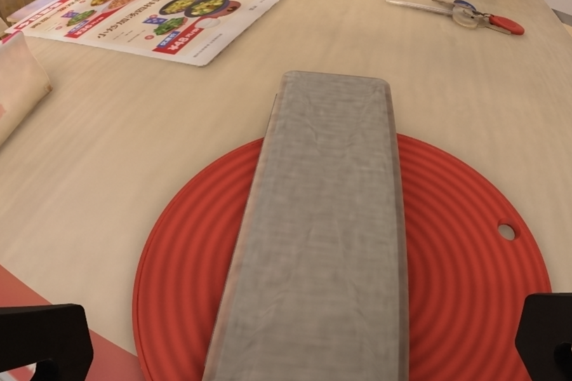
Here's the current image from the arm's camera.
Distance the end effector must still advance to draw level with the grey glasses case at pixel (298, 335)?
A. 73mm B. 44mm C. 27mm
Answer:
C
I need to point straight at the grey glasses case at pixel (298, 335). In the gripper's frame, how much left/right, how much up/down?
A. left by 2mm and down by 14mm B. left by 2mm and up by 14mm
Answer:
A
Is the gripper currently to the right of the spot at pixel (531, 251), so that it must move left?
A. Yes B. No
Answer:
B
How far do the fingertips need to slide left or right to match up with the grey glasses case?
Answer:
left by 2mm
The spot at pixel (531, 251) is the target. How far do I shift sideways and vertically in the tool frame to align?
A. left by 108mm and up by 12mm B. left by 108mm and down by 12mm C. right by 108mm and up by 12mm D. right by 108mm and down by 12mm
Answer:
D
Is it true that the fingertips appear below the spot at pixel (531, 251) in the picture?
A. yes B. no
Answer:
A
